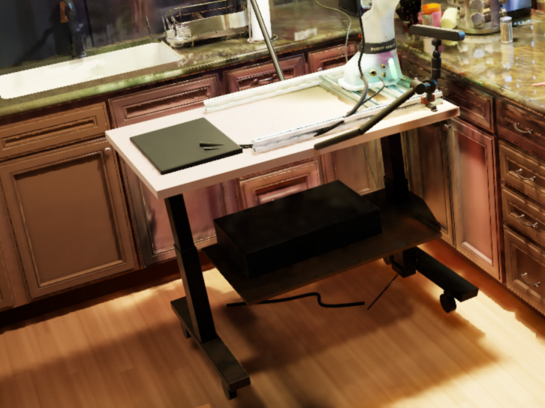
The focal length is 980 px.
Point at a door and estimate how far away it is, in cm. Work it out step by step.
Pixel: (69, 189)
Edge pixels: (10, 233), (125, 204)
Apparent size = sqrt((125 - 10)^2 + (233 - 204)^2) = 119 px
Real size ≈ 44.1 cm
Distance = focal length * real size / apparent size = 980 * 44.1 / 119 = 363.2 cm
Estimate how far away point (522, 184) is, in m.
3.30
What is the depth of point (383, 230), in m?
3.38
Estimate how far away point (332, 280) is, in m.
4.00
